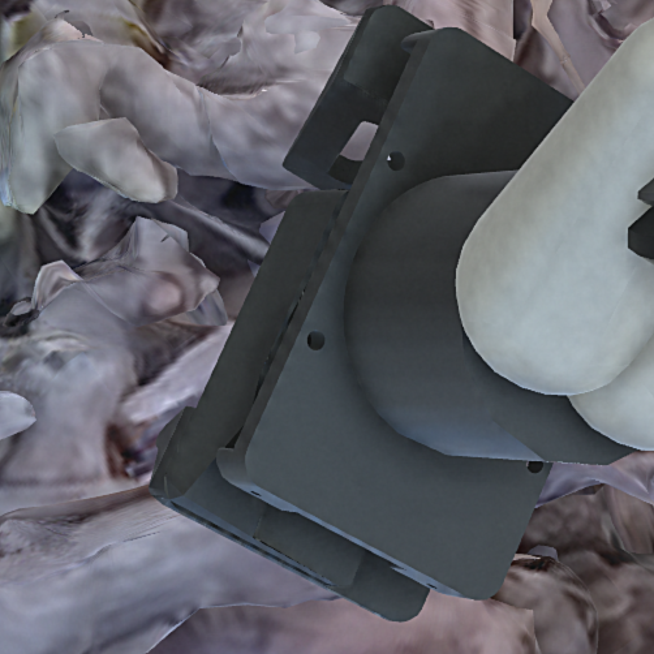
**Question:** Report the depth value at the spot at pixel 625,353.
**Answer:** It's 50.7 centimetres away.

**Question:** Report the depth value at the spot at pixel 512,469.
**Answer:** It's 57.6 centimetres away.

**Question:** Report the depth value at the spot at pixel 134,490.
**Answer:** It's 81.4 centimetres away.

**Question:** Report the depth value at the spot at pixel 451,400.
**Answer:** It's 53.0 centimetres away.

